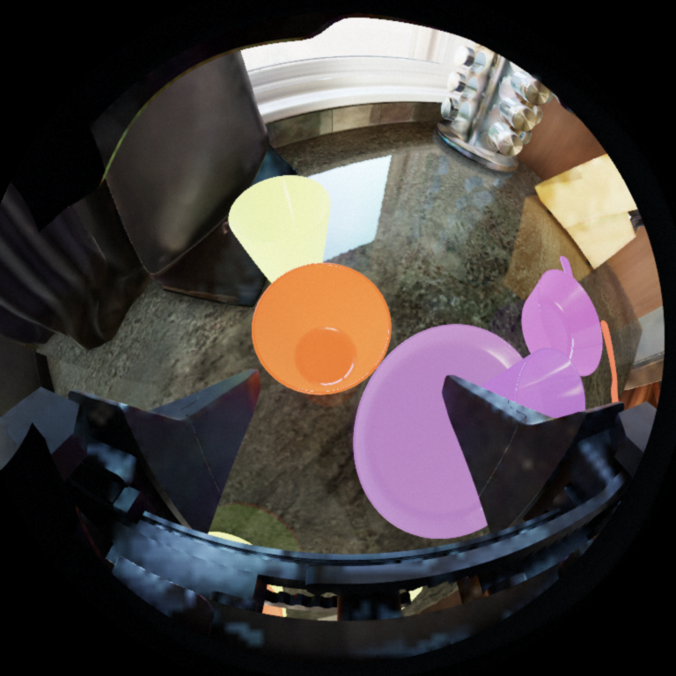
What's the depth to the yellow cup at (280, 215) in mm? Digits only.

208

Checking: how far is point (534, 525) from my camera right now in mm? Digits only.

35

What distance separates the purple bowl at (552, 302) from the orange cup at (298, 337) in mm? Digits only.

305

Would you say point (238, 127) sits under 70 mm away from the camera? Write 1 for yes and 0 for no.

0

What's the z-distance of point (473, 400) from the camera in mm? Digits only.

84

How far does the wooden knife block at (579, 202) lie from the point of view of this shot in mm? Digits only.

223

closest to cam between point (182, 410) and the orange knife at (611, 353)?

point (182, 410)

